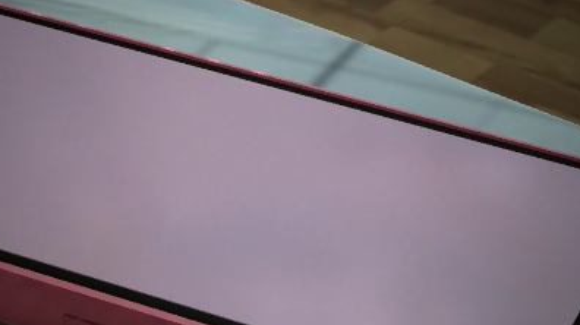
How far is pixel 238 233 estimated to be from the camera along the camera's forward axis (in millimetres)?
316

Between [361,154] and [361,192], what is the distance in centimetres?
1.2

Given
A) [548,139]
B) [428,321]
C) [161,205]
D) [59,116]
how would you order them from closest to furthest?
[428,321] → [161,205] → [59,116] → [548,139]

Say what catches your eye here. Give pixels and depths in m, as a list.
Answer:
- pink phone [353, 281]: 0.307 m

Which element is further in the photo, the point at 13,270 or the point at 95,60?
the point at 95,60

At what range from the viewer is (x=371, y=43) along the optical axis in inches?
80.09

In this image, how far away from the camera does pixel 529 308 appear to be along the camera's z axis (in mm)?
305

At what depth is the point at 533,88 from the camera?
1.978 metres

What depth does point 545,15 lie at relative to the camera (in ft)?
6.927

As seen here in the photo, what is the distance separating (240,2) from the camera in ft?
1.336

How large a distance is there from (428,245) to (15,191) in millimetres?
64

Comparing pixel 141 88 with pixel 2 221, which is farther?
pixel 141 88

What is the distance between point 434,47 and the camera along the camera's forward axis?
2.035m

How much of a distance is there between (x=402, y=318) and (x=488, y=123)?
80 millimetres

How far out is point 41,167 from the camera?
0.329m

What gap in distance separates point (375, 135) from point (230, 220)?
3.7 centimetres

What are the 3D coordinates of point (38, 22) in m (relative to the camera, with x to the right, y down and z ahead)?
(-0.044, -0.025, 0.371)

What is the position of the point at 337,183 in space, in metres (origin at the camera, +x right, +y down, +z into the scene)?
(0.007, 0.003, 0.331)
